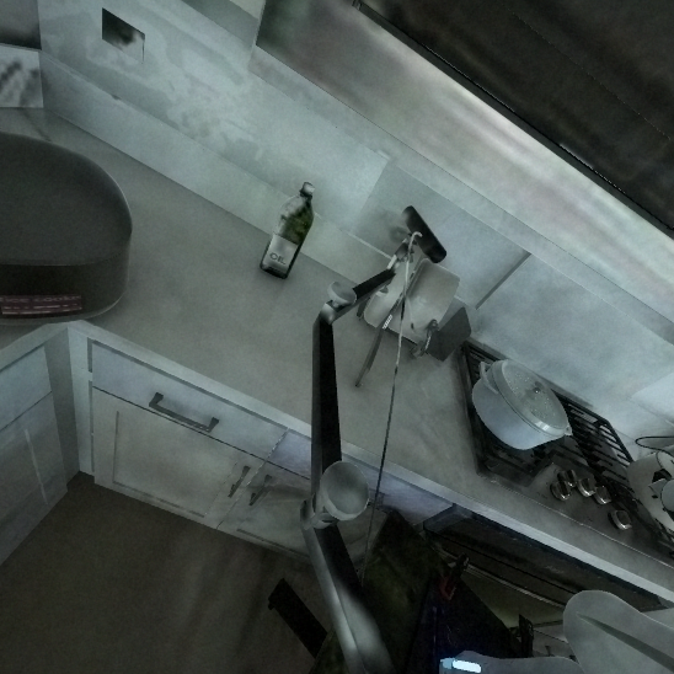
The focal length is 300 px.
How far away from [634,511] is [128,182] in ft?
5.89

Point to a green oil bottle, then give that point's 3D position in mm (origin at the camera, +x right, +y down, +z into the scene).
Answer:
(289, 224), at (-122, -318, 804)

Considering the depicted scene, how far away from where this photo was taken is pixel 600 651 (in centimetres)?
39.2

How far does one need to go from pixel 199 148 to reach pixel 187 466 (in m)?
0.97

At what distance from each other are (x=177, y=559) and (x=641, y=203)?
156.7 cm

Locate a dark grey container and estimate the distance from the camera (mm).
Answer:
(48,222), 459 mm

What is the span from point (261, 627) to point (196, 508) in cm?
48.4

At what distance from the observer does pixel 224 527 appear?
1.15 meters

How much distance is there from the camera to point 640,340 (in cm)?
101.5

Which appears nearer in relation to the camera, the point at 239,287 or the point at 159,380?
the point at 159,380

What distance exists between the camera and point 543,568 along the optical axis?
0.86 m

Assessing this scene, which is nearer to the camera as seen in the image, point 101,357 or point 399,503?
point 101,357

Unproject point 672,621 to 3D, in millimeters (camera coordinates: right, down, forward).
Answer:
(1050, 870, 934)

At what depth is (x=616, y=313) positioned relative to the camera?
97.3 centimetres

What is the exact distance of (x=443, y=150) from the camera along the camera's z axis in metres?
0.33

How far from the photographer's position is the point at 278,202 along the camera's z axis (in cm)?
99.2

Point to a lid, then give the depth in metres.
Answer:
(533, 400), 0.793 metres

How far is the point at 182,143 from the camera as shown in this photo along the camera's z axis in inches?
37.07

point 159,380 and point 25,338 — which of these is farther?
point 159,380

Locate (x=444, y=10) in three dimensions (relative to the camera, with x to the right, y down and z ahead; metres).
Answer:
(0.107, -0.322, 0.260)
